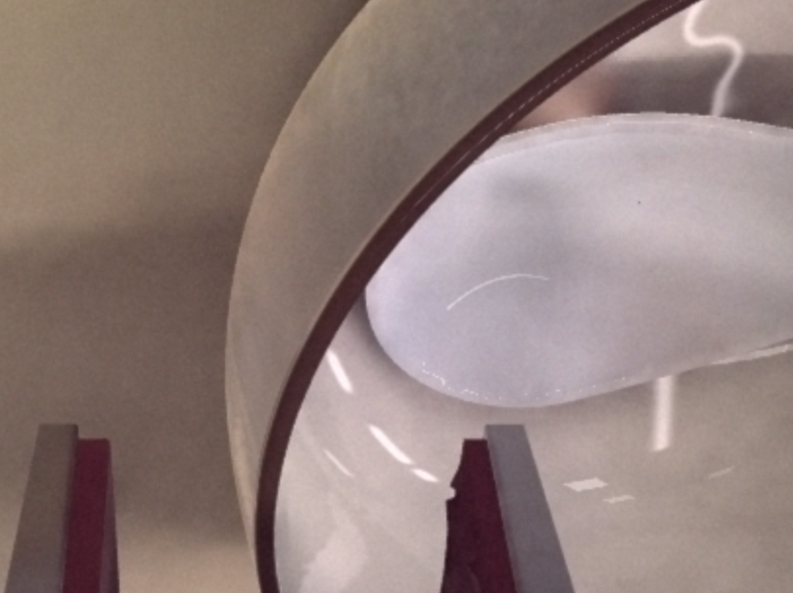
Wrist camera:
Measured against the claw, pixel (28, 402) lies left.
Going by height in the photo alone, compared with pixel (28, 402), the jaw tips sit lower.
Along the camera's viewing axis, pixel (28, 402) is 21.5 cm out.
